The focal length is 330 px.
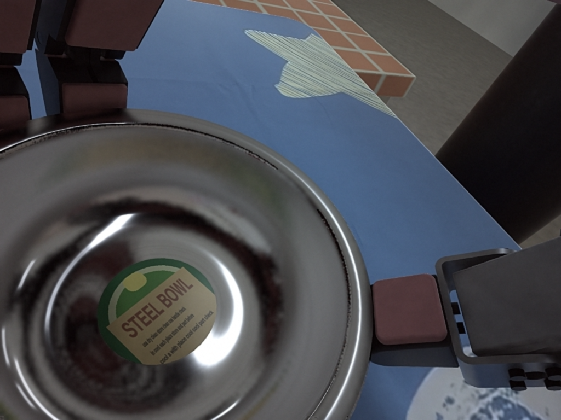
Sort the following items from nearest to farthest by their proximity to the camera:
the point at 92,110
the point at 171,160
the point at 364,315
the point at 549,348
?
1. the point at 549,348
2. the point at 364,315
3. the point at 92,110
4. the point at 171,160

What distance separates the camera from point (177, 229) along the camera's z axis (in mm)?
159

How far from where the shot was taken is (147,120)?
0.138 meters

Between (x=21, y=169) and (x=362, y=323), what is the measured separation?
12.6cm

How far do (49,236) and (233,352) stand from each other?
3.34 inches

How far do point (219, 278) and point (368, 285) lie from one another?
2.66 inches

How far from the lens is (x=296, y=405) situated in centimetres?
9.8

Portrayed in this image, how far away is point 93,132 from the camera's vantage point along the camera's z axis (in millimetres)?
128

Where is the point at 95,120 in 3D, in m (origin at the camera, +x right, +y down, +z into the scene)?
(-0.072, -0.035, 0.128)

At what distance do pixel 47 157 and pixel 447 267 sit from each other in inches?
5.80

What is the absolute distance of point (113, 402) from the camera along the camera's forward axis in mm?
108

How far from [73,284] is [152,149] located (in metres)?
0.063

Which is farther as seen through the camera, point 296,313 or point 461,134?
point 461,134

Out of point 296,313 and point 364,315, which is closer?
point 364,315

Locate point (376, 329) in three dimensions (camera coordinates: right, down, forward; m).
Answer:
(0.030, 0.038, 0.104)

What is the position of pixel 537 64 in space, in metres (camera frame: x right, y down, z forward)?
(0.262, -0.149, 0.337)

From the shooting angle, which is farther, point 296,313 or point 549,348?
point 296,313

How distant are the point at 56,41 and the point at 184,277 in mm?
100

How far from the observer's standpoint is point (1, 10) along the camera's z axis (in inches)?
3.38

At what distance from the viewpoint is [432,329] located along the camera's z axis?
9.6 cm

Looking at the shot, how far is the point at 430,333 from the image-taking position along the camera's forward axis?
0.096 meters

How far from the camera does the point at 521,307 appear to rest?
0.091 metres

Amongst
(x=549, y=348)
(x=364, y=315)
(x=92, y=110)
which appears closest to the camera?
(x=549, y=348)
